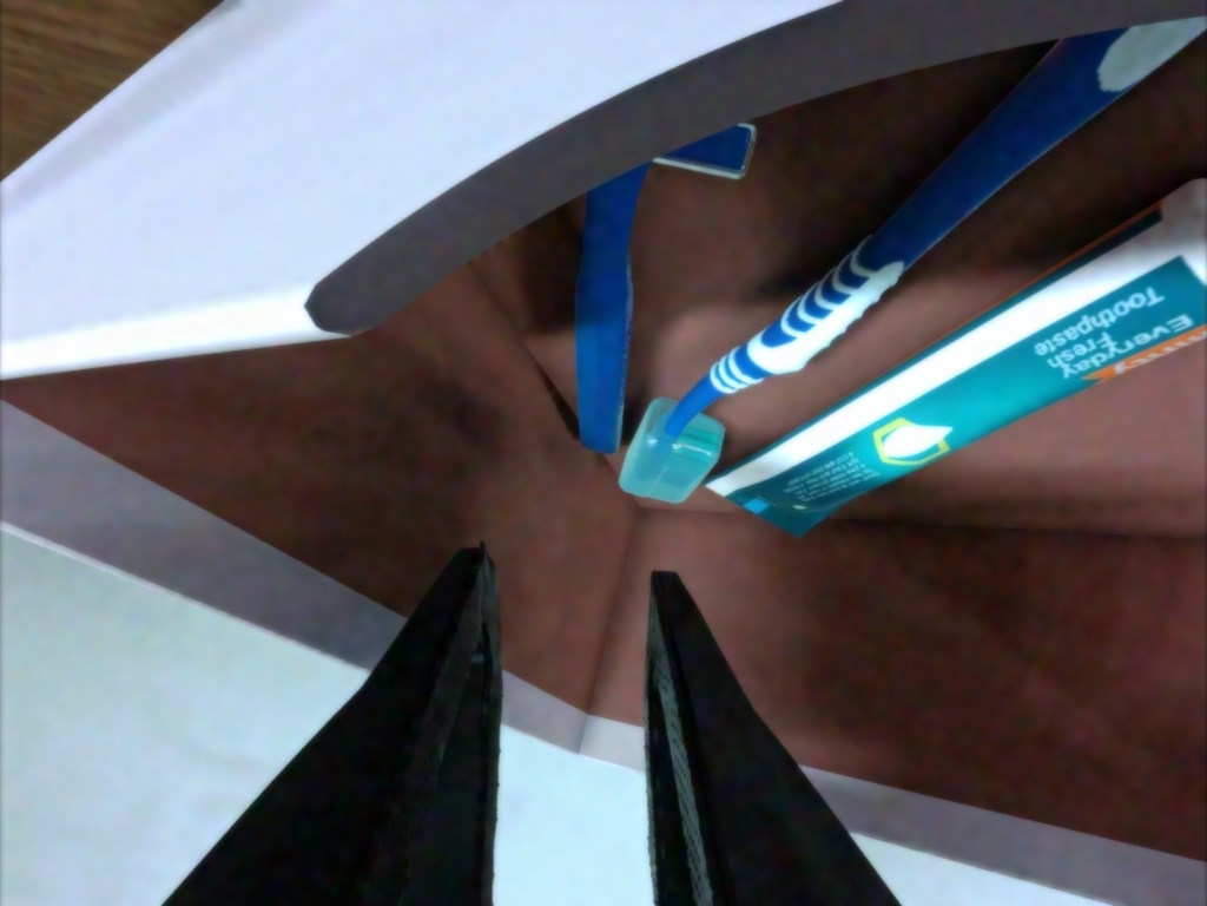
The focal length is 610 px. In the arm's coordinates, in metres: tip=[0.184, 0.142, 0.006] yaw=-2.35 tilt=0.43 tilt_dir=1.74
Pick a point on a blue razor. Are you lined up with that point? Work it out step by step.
Blue razor: pixel (600, 409)
Where the gripper would land: (664, 284)
Offset right in the picture ≈ -0.011 m
Offset up in the picture ≈ -0.030 m
Picture right, in the arm's axes = (cos(yaw), sin(yaw)) = (cos(-2.35), sin(-2.35)) = (-0.703, -0.711)
Picture up, in the arm's axes = (-sin(yaw), cos(yaw)) = (0.711, -0.703)
Move = offset right × picture right + offset up × picture up = -0.011 × (-0.703, -0.711) + (-0.030) × (0.711, -0.703) = (-0.014, 0.029) m
Target = tip + move = (0.184, 0.142) + (-0.014, 0.029) = (0.170, 0.171) m
Distance to move = √((-0.014)² + 0.029²) = 0.032 m
Lined up (within 0.02 m)? 0.032 ≥ 0.02, so no
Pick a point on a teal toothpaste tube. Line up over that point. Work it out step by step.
Teal toothpaste tube: pixel (1063, 353)
Where the gripper would land: (664, 284)
Offset right in the picture ≈ 0.069 m
Offset up in the picture ≈ 0.021 m (measured in the arm's xy plane; from this camera angle, the point appears below the landing spot)
Picture right, in the arm's axes = (cos(yaw), sin(yaw)) = (cos(-2.35), sin(-2.35)) = (-0.703, -0.711)
Picture up, in the arm's axes = (-sin(yaw), cos(yaw)) = (0.711, -0.703)
Move = offset right × picture right + offset up × picture up = 0.069 × (-0.703, -0.711) + 0.021 × (0.711, -0.703) = (-0.034, -0.064) m
Target = tip + move = (0.184, 0.142) + (-0.034, -0.064) = (0.150, 0.078) m
Distance to move = √((-0.034)² + (-0.064)²) = 0.072 m
Lined up before the move (within 0.02 m)? 0.072 ≥ 0.02, so no
